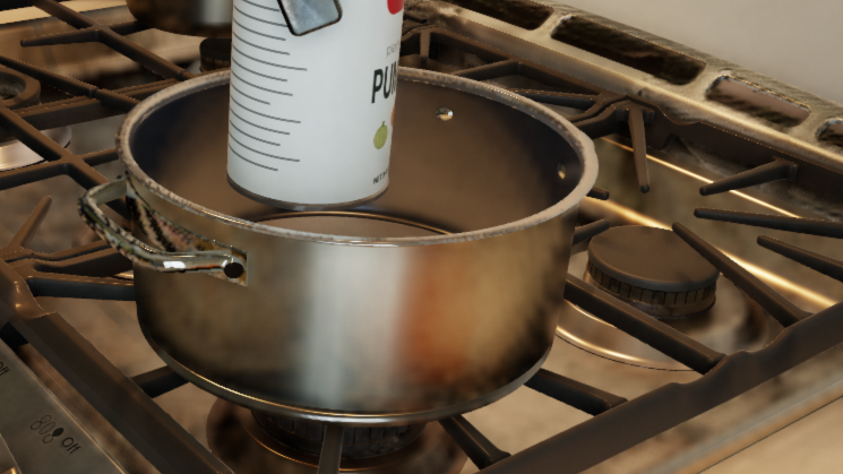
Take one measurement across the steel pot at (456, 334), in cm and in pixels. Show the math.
Physical size ≈ 20.7 cm
Edges: (109, 182), (563, 295)
Apparent size = √((563 - 109)² + (295 - 182)²) = 468 px
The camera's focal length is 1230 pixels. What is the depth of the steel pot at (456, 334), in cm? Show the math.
Depth = focal length · physical size / apparent size = 1230 · 20.7 / 468 = 54.4 cm
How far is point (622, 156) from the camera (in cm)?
90.7
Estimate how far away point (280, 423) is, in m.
0.61
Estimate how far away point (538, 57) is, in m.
0.98
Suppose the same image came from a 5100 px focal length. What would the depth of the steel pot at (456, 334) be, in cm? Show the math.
Depth = focal length · physical size / apparent size = 5100 · 20.7 / 468 = 225.6 cm
